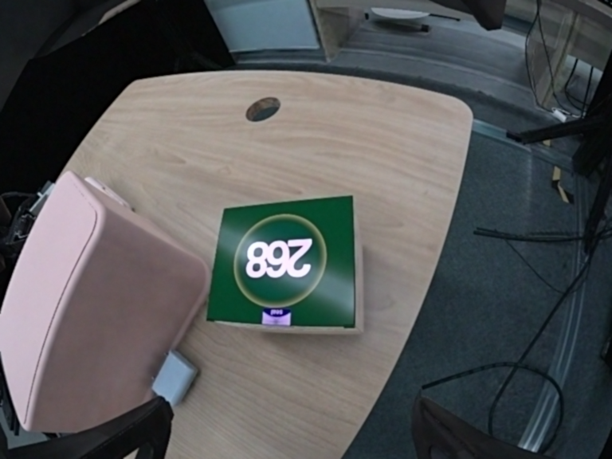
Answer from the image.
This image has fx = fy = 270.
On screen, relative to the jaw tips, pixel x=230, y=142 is higher.
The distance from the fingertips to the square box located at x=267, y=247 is 3.6 inches.
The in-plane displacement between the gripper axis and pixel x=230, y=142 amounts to 3.4 inches left and 5.0 inches up.
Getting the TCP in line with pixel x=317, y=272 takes 0.5 inches right and 1.3 inches up.
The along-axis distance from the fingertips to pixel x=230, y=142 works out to 10.3 inches.
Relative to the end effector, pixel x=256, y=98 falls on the left.
